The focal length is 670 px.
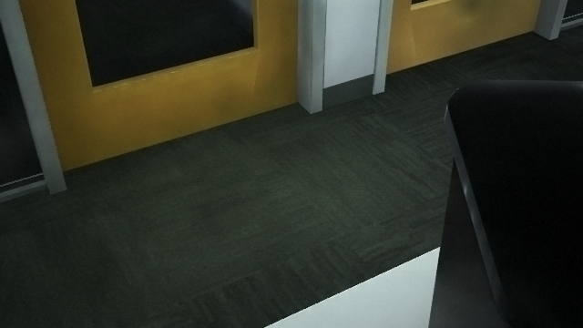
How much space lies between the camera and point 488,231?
0.188 m

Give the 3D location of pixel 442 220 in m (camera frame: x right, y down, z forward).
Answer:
(0.455, 0.172, 2.011)

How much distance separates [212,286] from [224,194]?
389 millimetres

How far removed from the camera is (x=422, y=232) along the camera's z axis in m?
1.969

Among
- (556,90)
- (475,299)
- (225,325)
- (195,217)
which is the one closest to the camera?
(475,299)

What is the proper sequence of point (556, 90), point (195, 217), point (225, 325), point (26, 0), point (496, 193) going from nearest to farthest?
point (496, 193) → point (556, 90) → point (225, 325) → point (26, 0) → point (195, 217)

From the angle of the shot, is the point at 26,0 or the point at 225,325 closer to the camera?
the point at 225,325

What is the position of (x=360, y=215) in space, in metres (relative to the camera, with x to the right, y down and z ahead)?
(0.209, 0.157, 2.030)

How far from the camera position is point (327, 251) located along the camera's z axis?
190.4 centimetres

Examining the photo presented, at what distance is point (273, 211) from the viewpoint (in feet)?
6.700

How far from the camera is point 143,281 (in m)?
1.812

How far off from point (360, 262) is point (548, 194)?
1.697m

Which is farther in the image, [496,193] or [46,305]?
[46,305]

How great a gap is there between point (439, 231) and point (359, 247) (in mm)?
251

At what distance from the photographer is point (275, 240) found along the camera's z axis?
76.47 inches

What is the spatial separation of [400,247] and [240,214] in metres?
0.491

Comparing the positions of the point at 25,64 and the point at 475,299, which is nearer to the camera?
the point at 475,299

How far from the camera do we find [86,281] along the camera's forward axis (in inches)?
71.22

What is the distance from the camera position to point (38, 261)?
186.9cm

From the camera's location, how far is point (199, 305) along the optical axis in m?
1.743

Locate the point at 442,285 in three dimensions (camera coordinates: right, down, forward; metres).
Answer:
(0.063, 0.051, 0.277)

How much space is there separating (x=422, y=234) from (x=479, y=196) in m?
1.804

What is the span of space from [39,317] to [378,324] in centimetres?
154.3
